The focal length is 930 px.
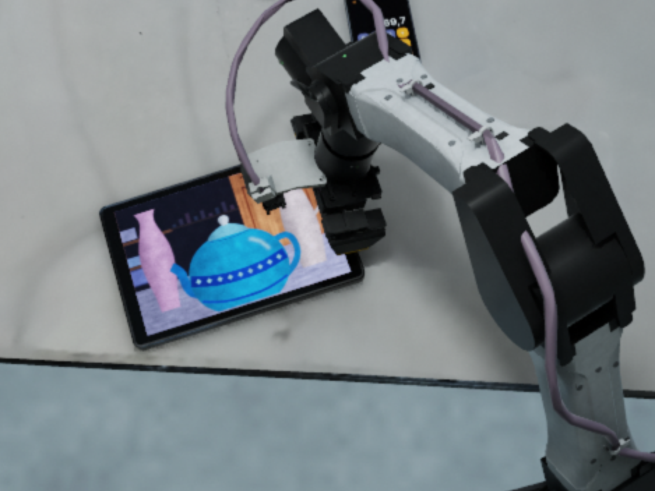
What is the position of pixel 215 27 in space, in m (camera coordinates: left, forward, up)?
(0.135, 1.120, 0.264)

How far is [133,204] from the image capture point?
1.03 meters

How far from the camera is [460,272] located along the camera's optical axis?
1013mm

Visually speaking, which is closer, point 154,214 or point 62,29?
point 154,214

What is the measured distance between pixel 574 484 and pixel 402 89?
348 mm

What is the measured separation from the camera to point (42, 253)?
1.02 metres

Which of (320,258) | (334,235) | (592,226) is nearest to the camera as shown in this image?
(592,226)

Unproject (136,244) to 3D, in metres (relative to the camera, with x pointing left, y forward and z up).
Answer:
(0.209, 1.010, 0.001)

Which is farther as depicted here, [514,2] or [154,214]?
[514,2]

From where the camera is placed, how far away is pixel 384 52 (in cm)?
75.3

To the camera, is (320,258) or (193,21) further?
(193,21)

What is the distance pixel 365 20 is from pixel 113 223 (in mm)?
382

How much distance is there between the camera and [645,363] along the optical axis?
3.211 ft

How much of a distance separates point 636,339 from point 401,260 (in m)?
0.25

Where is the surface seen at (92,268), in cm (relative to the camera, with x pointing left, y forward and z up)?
(25.9, 101.6, -2.6)

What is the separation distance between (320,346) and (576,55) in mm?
455

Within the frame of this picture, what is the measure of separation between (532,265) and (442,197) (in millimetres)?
448

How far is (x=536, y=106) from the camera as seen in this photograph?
1079 millimetres

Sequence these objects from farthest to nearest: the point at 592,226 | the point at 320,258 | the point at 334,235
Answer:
the point at 320,258 > the point at 334,235 > the point at 592,226

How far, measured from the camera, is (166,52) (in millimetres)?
1109

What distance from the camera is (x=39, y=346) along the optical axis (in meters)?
0.99

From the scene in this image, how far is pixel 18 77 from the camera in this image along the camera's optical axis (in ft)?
3.60

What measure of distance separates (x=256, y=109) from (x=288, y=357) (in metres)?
0.30
